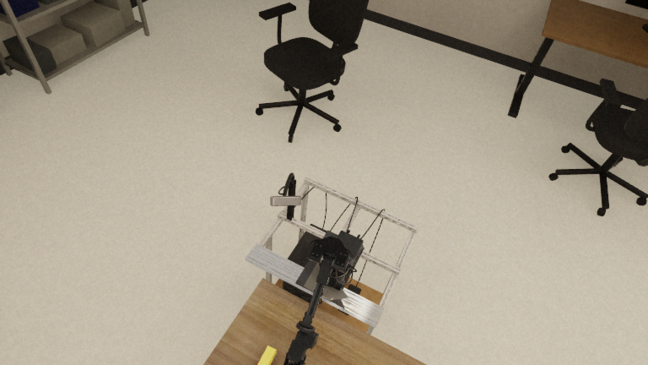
Seen from the camera, the point at [405, 225] lies at a depth of 1.6 m.
The distance from the point at [354, 263] to the point at [405, 225] is 0.3 m.
By my estimate, the point at [360, 286] is 2.0 m from the camera.
